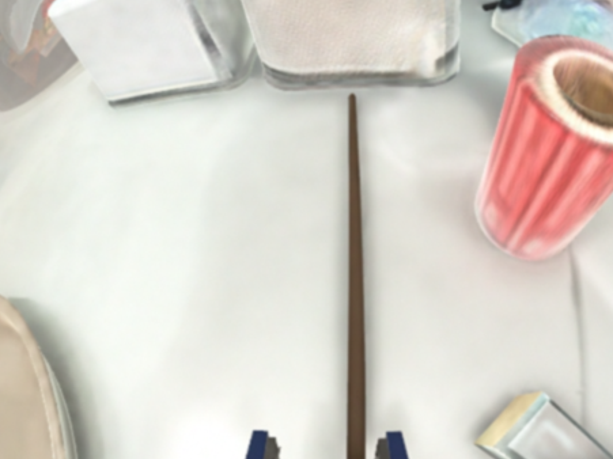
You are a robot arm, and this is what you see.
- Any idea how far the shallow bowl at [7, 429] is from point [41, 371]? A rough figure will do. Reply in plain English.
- The real-world distance between the shallow bowl at [7, 429] and point [41, 371] is approximately 8 centimetres.
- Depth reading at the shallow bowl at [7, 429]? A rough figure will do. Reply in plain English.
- From the viewpoint of this photo, the shallow bowl at [7, 429] is 16 centimetres away.
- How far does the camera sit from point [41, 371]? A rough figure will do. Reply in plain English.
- Measured from the camera, point [41, 371] is 14 centimetres away.
